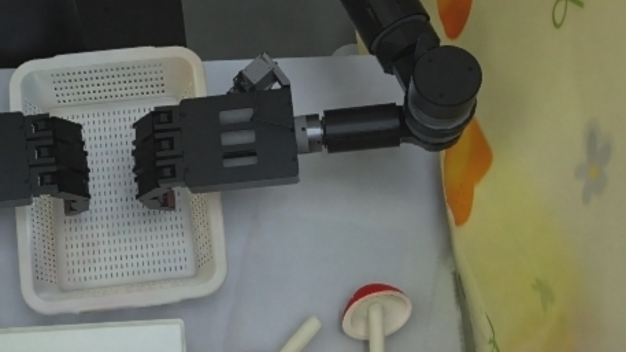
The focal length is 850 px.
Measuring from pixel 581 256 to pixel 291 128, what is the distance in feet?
1.081

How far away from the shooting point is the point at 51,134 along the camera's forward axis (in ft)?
3.188

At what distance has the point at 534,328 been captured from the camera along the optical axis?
100.5 centimetres

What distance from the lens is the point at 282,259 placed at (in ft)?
4.020

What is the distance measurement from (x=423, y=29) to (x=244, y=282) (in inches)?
18.27

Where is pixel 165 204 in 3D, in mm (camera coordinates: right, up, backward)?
(-191, -37, -1079)

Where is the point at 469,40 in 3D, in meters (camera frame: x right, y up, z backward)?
(0.203, 0.179, -1.159)

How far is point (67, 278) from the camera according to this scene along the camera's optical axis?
1167 mm

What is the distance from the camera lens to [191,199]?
1.206m

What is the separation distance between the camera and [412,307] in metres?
1.237

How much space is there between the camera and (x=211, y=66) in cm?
128.3

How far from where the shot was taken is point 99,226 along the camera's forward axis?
3.913 ft

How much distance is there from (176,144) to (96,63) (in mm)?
255

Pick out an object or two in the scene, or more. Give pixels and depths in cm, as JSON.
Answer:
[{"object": "white basket", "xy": [118, 291], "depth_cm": 110.3}]
